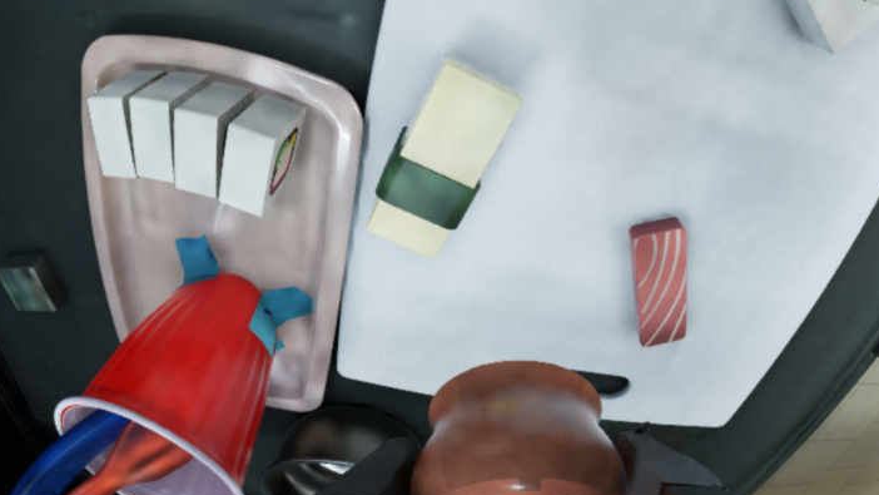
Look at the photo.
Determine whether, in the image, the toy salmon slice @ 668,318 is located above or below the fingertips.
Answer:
In the image, the toy salmon slice @ 668,318 is above the fingertips.
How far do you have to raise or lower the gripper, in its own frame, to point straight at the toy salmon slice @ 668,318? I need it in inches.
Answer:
The gripper should go 1.1 inches down.
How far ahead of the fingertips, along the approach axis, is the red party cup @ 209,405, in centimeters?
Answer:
6.8 centimeters ahead.
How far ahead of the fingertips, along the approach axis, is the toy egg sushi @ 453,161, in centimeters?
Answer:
9.0 centimeters ahead.
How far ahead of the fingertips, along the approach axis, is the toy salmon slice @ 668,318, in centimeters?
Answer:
14.6 centimeters ahead.
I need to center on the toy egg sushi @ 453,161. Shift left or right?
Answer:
My answer: left.
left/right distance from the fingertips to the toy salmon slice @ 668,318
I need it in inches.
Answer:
3.4 inches to the right, more or less.
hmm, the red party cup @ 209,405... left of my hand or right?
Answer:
Left, no doubt.
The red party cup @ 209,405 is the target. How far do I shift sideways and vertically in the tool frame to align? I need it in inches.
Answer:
The gripper should go 4.9 inches to the left and 1.5 inches down.
